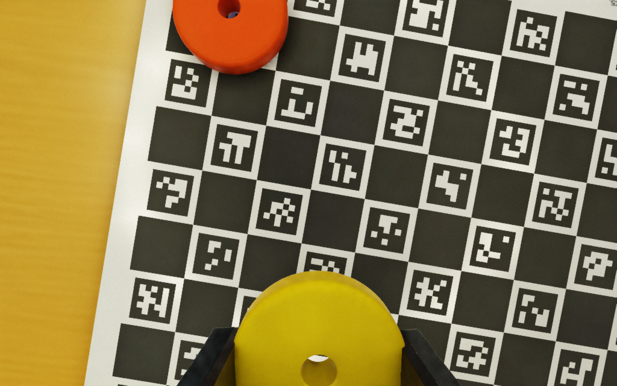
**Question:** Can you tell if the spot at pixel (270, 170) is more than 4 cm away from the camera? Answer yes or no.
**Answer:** yes

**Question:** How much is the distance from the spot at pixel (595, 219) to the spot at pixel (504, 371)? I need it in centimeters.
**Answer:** 6.6 cm

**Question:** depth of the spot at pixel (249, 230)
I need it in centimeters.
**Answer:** 10.5 cm

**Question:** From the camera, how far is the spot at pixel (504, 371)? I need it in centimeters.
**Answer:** 10.8 cm

